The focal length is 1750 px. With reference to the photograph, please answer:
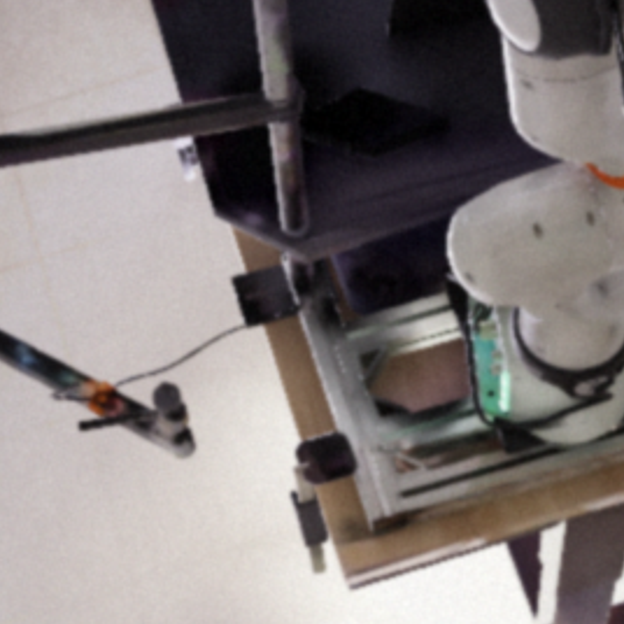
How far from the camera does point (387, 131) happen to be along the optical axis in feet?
6.34

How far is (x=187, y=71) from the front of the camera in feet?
6.65

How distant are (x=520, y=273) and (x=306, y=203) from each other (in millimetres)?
373

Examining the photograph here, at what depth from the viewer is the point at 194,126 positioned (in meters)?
1.70

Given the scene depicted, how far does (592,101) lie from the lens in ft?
4.78

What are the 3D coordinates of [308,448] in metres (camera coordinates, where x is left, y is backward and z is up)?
(0.004, -1.884, -0.147)

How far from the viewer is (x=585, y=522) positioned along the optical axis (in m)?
1.97

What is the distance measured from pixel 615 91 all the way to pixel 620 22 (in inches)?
7.72

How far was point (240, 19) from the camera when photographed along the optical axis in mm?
2057

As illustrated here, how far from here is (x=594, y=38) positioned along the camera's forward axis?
1.29m

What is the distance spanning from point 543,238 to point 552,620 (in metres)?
0.85

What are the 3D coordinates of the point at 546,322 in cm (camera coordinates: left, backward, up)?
(-22.2, -167.9, -1.1)

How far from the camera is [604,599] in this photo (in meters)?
2.24

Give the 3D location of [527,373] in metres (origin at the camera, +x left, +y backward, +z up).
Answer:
(-0.221, -1.804, -0.064)

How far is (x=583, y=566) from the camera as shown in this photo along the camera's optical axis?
209.2cm
